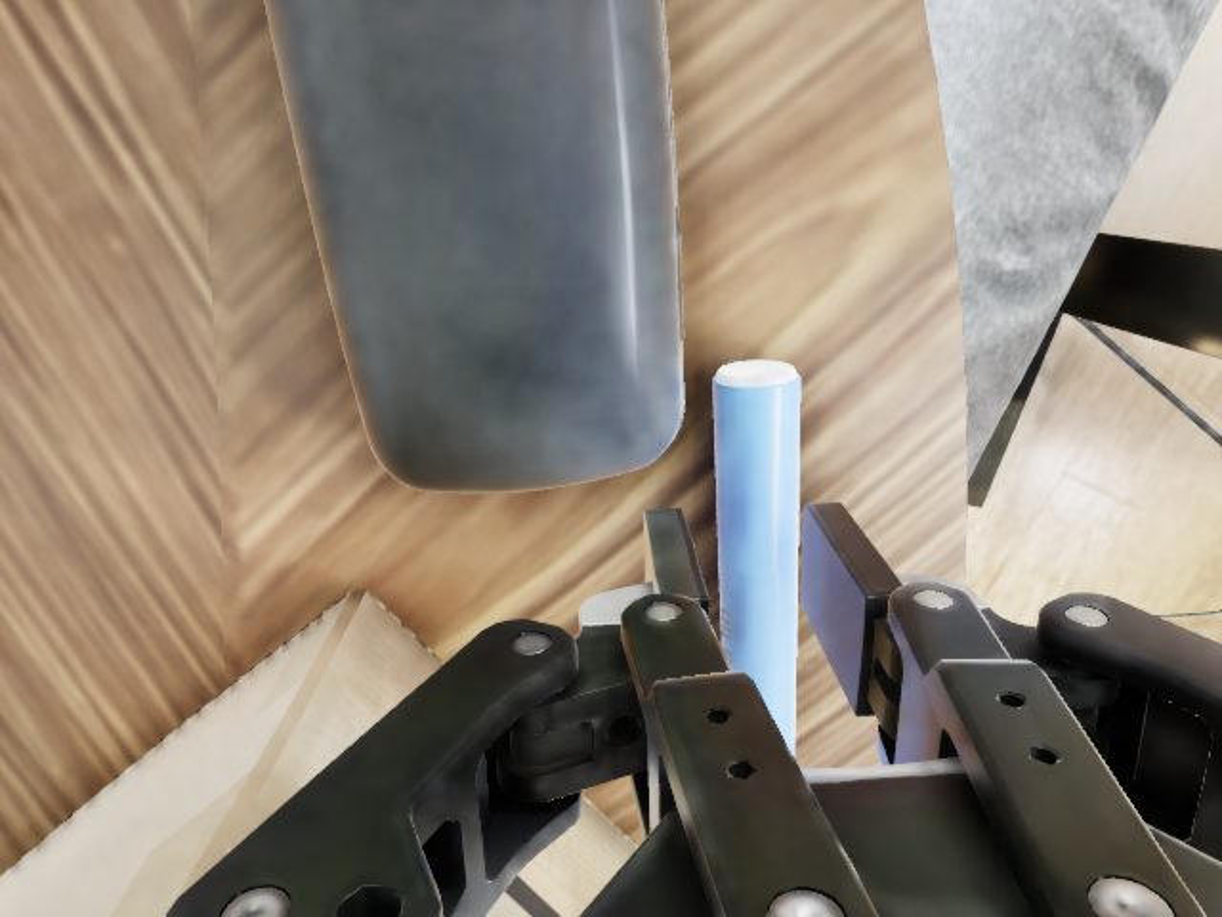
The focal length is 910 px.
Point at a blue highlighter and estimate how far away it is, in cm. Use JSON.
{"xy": [762, 614], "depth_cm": 19.5}
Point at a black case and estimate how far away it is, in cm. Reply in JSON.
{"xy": [512, 165], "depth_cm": 14.7}
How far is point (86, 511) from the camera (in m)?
0.20
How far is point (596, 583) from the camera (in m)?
0.21
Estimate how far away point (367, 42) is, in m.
0.14
